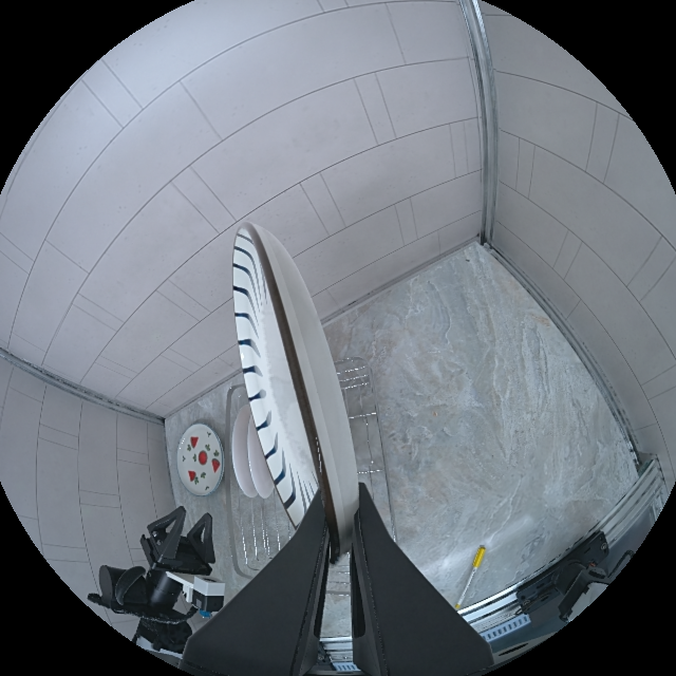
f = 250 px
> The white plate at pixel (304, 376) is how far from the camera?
Close to 57 millimetres.
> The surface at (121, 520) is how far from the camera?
Close to 379 millimetres.
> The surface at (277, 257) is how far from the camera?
Close to 73 millimetres.
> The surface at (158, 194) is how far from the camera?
Close to 270 millimetres.
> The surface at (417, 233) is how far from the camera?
Close to 525 millimetres.
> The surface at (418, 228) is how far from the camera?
Close to 514 millimetres.
